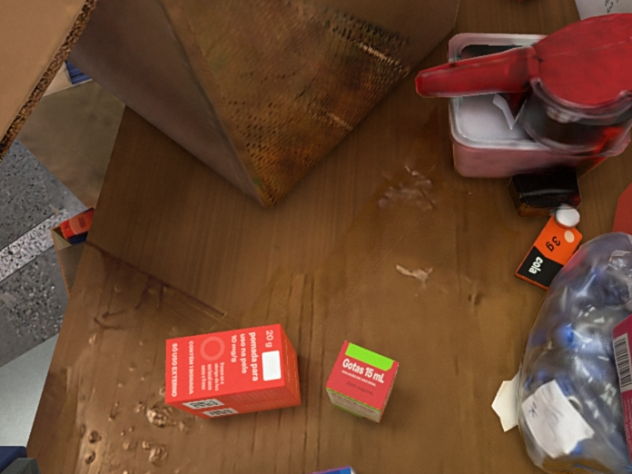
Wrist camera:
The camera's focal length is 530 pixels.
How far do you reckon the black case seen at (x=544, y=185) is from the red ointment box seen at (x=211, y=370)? 323 millimetres
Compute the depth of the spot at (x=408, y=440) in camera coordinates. 406 millimetres
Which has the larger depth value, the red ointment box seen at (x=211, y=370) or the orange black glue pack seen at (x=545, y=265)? the orange black glue pack
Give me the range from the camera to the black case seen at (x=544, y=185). 460 millimetres
